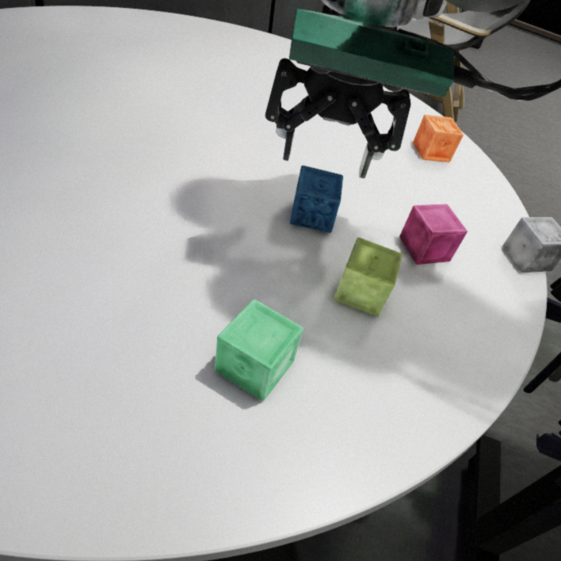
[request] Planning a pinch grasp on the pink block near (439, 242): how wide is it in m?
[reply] That'd be about 0.089 m.
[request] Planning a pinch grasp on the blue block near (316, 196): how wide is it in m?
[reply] That'd be about 0.054 m.
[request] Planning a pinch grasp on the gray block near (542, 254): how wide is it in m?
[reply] That'd be about 0.078 m.
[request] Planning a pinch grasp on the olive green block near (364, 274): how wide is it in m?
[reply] That'd be about 0.054 m.
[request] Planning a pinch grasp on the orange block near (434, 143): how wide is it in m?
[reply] That'd be about 0.074 m.
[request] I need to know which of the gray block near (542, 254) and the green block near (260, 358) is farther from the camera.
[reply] I'd go with the gray block.
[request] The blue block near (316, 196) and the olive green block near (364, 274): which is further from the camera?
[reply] It would be the blue block.
